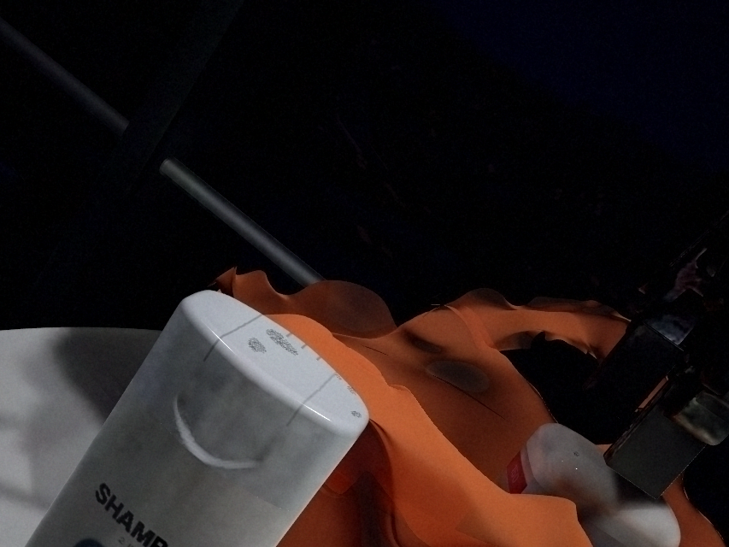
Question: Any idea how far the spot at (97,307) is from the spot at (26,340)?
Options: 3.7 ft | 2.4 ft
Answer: 3.7 ft

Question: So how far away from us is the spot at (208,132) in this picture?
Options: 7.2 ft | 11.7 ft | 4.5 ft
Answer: 4.5 ft

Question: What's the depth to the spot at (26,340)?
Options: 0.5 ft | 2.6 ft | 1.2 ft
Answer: 1.2 ft

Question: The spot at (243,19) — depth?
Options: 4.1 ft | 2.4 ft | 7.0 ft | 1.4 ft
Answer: 4.1 ft

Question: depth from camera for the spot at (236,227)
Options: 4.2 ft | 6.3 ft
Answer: 4.2 ft

